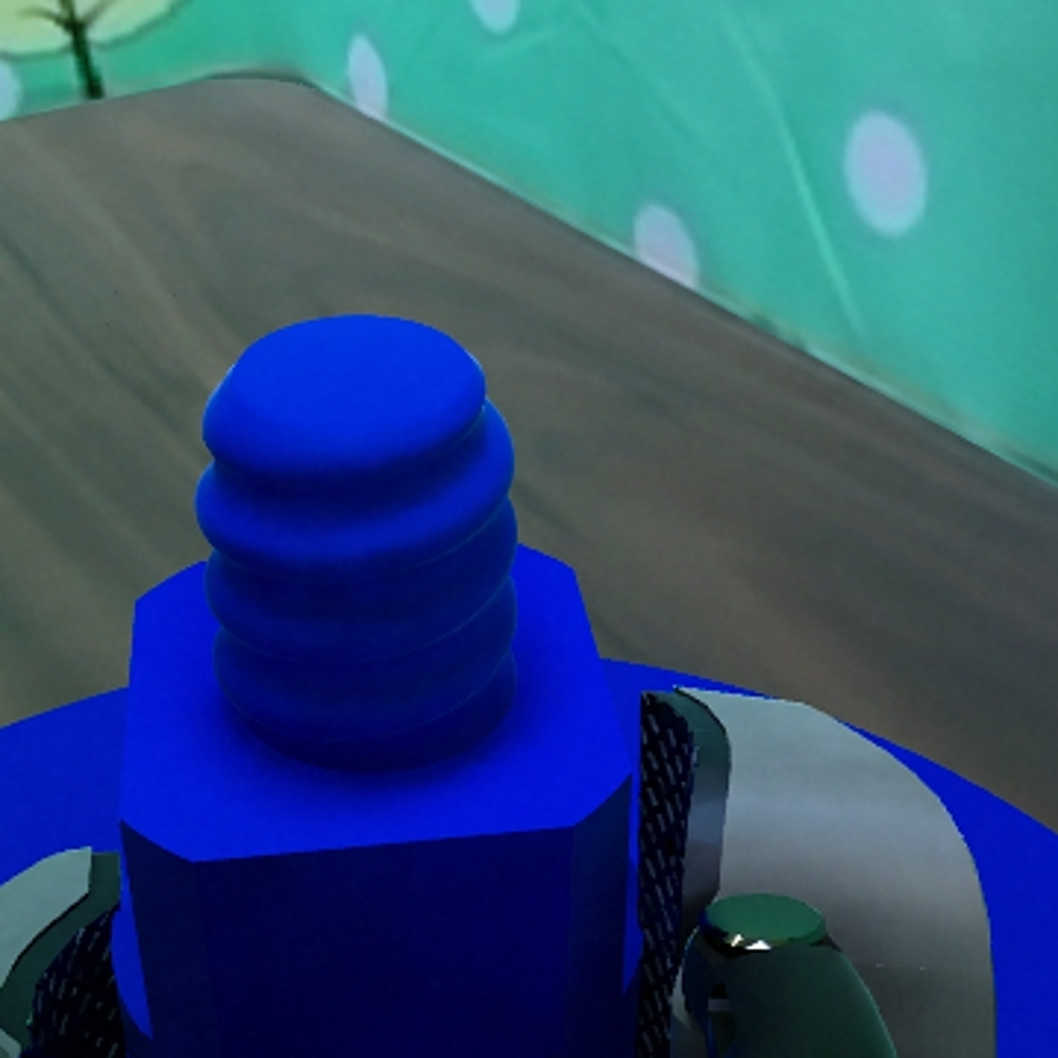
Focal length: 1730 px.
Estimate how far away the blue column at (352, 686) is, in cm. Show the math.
Actual size: about 3.5 cm
Edge pixels: (130, 686), (607, 686)
Apparent size = 607 - 130 = 477 px
Depth = focal length * actual size / apparent size = 1730 * 3.5 / 477 = 12.7 cm
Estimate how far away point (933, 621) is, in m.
0.34
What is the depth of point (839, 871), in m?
0.11
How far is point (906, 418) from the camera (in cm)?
40.4
